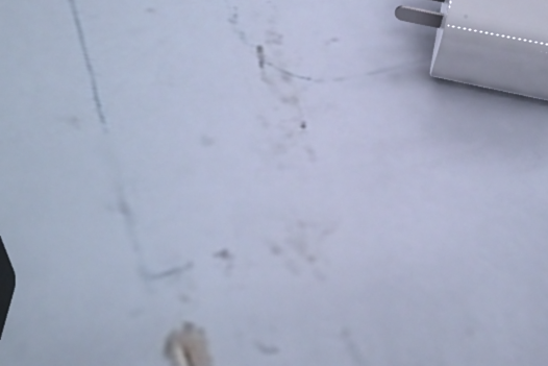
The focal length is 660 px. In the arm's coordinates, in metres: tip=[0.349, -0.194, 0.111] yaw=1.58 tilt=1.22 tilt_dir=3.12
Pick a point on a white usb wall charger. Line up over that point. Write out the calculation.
White usb wall charger: at (547, 37)
Spot straight below the gripper: below the picture
Offset right in the picture ~ 0.070 m
Offset up in the picture ~ 0.107 m
Picture right, in the arm's axes = (cos(yaw), sin(yaw)) = (cos(1.58), sin(1.58)) = (-0.009, 1.000)
Picture up, in the arm's axes = (-sin(yaw), cos(yaw)) = (-1.000, -0.009)
Move = offset right * picture right + offset up * picture up = 0.070 * (-0.009, 1.000) + 0.107 * (-1.000, -0.009) = (-0.108, 0.069) m
Target = tip + move = (0.349, -0.194) + (-0.108, 0.069) = (0.241, -0.125) m
Length of the move = sqrt((-0.108)**2 + 0.069**2) = 0.128 m
Already lined up (within 0.02 m)? 0.128 >= 0.02, so no
